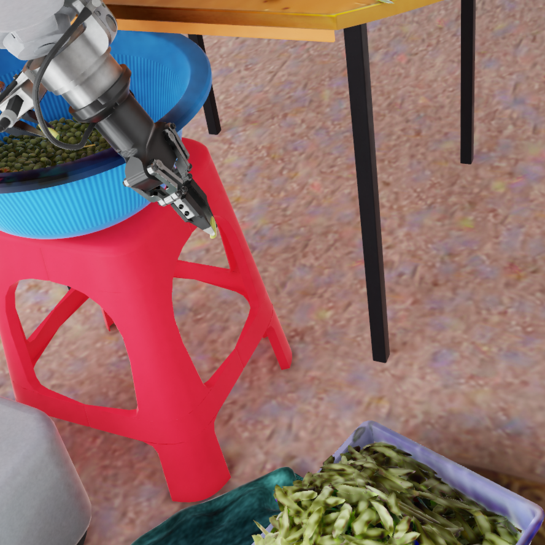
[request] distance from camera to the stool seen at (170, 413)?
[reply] About 4.1 ft.
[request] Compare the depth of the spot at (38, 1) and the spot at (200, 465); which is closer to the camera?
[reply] The spot at (38, 1) is closest.
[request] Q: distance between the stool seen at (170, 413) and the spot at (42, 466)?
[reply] 0.7 ft or so.
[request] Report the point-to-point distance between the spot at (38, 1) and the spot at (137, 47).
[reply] Somewhere around 1.9 ft.
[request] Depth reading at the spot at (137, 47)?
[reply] About 4.1 ft.
